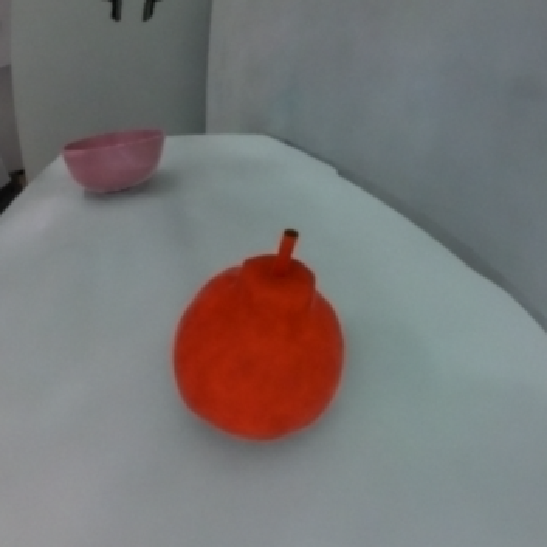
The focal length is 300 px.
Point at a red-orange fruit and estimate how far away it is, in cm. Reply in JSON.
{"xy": [285, 372], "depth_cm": 10.3}
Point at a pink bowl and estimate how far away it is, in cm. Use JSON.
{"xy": [134, 154], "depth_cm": 30.4}
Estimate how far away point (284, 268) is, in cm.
10.7
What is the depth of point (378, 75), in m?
0.34
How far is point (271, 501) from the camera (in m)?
0.11
